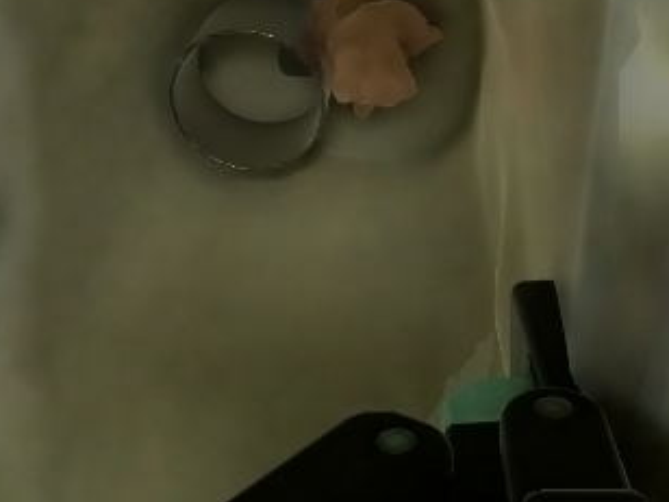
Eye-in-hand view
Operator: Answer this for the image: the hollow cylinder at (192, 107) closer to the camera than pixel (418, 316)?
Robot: Nope.
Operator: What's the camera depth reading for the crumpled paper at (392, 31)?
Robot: About 36.8 cm.
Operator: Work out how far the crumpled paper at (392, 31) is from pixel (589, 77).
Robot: About 24.6 cm.
